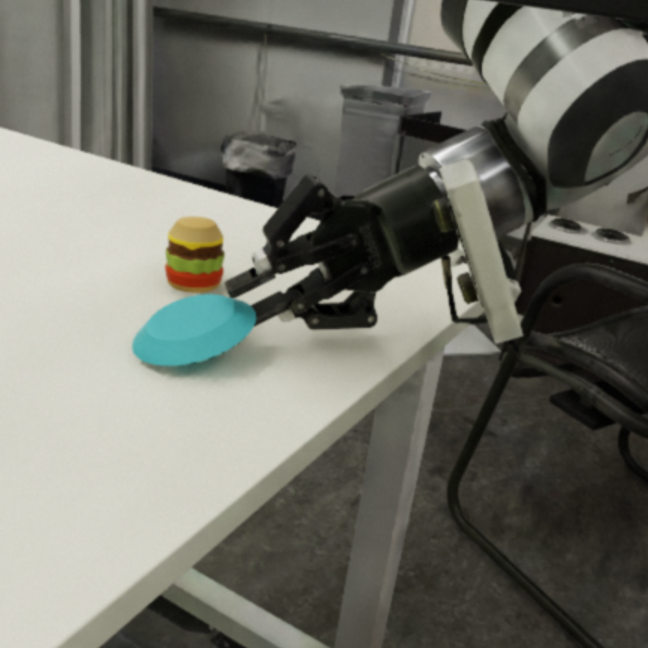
[INFO] straight-line distance the spot at (644, 268) to the blue dish at (199, 329): 1.92 meters
[INFO] sensor-to-toy burger at (204, 240) distance: 0.64 meters
[INFO] the blue dish at (199, 329) z distance from camera: 0.53 meters
[INFO] the black chair at (593, 407) z-depth: 1.37 meters
[INFO] estimated depth of the spot at (644, 268): 2.13 meters
